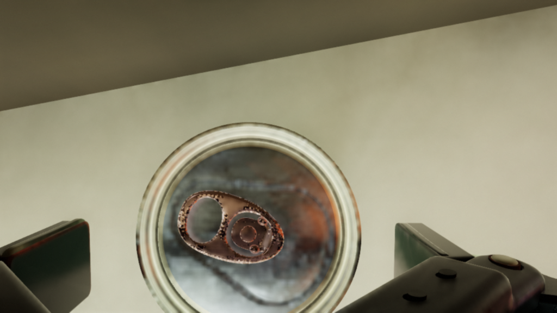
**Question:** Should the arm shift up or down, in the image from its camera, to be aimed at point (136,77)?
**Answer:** up

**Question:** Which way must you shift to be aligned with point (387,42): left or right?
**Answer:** right

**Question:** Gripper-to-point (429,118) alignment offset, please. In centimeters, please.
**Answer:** right 8.1, up 4.0

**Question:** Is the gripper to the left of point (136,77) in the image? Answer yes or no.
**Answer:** no

